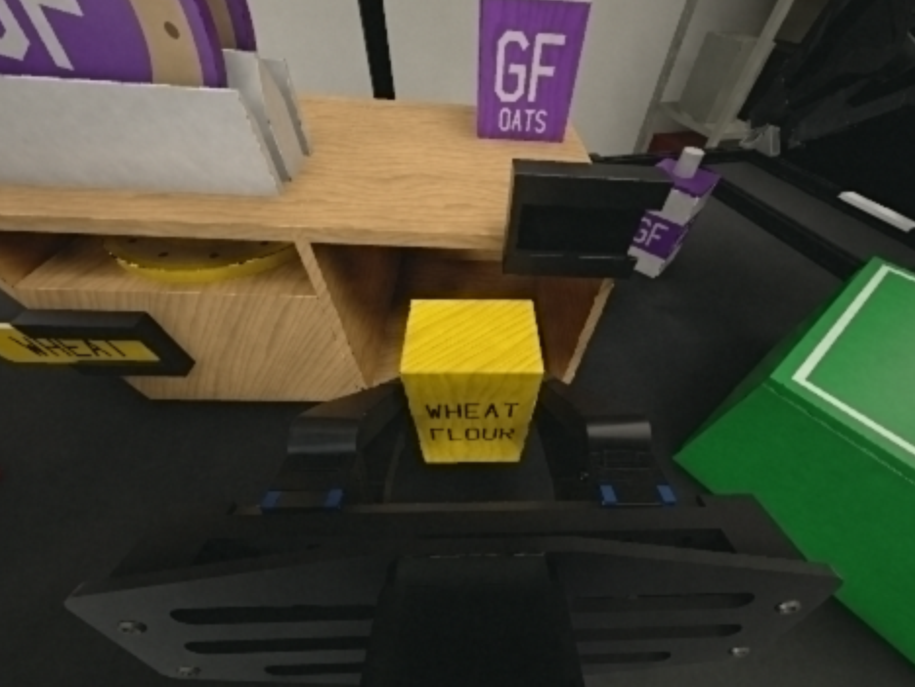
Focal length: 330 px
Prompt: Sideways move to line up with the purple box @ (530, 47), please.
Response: right by 3.3 cm

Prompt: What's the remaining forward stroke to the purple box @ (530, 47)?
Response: approximately 9.3 cm

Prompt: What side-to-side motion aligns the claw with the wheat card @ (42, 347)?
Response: left by 22.2 cm

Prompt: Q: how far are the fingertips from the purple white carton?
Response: approximately 27.5 cm

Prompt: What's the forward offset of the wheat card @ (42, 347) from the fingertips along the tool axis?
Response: approximately 2.2 cm

